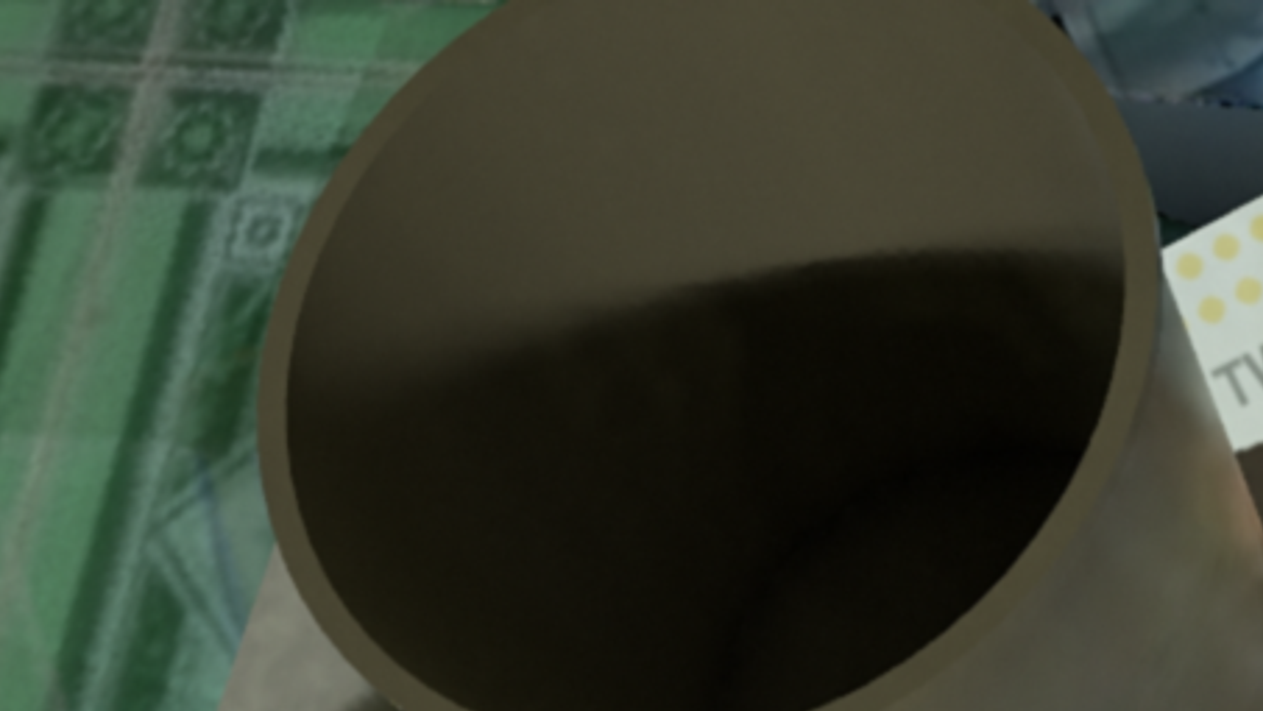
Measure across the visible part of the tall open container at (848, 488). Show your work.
True size ≈ 14.0 cm
Endpoints: (346, 658), (1201, 370)
Size in the image = √((1201 − 346)² + (658 − 370)²) = 902 px
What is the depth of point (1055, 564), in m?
0.624
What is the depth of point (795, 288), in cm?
77.0
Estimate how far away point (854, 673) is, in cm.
81.8
